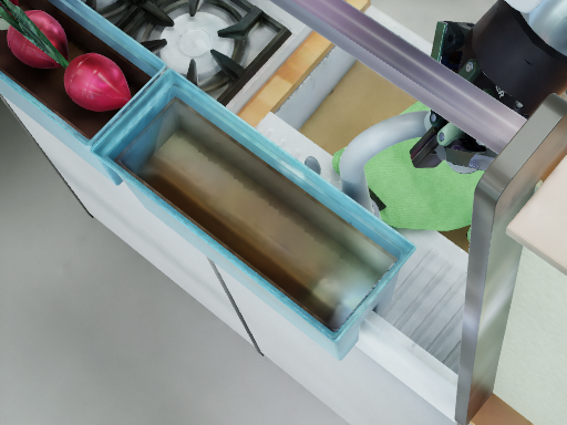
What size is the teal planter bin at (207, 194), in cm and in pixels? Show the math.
Physical span ~ 26.8 cm
Edges: (129, 107), (384, 308)
Span in the image = sqrt((384 - 129)**2 + (308 - 107)**2) = 325 px
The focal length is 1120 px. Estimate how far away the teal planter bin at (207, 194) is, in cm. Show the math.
Depth = focal length * physical span / span in the image = 1120 * 26.8 / 325 = 92.4 cm
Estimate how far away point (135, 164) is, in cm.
96.2
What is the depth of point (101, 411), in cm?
159.7
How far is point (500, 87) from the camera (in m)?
0.729
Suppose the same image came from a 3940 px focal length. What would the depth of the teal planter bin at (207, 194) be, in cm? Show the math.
Depth = focal length * physical span / span in the image = 3940 * 26.8 / 325 = 324.9 cm
